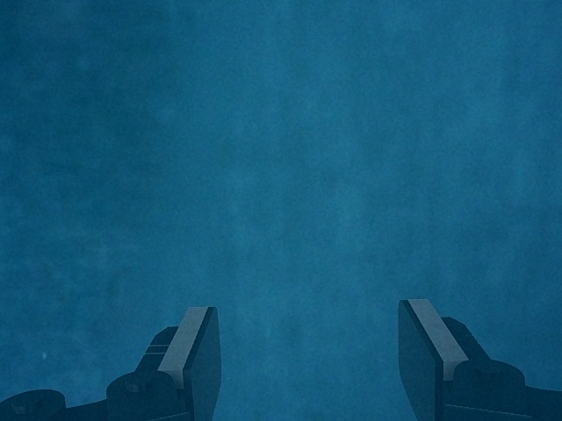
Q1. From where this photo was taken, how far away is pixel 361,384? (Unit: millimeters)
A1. 339

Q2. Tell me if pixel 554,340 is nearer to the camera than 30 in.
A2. Yes.

